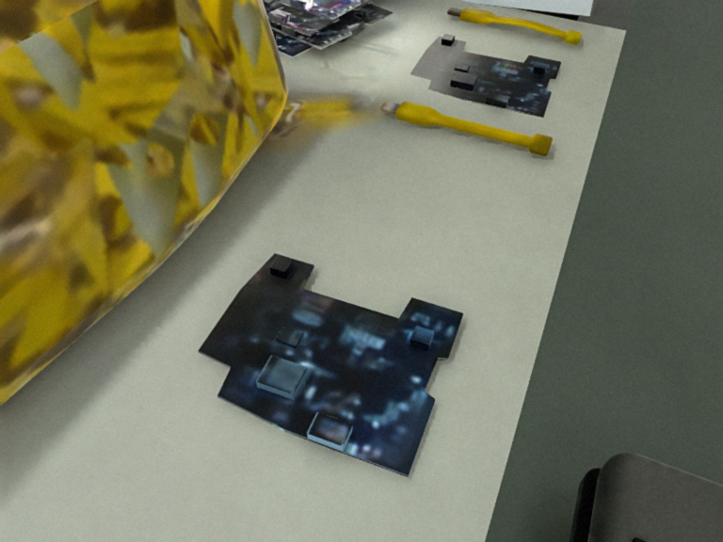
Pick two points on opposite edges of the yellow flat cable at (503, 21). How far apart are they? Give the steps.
True size ~ 6.7 cm
Endpoints: (448, 9), (580, 38)
Size in the image = sqrt((580 - 448)**2 + (38 - 9)**2) = 135 px
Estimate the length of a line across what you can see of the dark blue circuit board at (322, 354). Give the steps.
True size ~ 5.8 cm
Endpoints: (220, 318), (425, 391)
Size in the image = sqrt((425 - 220)**2 + (391 - 318)**2) = 218 px
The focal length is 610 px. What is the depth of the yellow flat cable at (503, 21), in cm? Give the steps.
Distance from the camera = focal length * true size / size in the image = 610 * 6.7 / 135 = 30.3 cm
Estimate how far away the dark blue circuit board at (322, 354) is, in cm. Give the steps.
Distance from the camera = focal length * true size / size in the image = 610 * 5.8 / 218 = 16.2 cm
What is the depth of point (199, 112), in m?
0.178
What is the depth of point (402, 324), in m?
0.163
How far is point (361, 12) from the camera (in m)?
0.287
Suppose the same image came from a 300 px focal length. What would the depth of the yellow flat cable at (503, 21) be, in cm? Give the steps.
Distance from the camera = focal length * true size / size in the image = 300 * 6.7 / 135 = 14.9 cm
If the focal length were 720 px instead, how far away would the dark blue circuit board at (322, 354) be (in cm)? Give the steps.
Distance from the camera = focal length * true size / size in the image = 720 * 5.8 / 218 = 19.2 cm
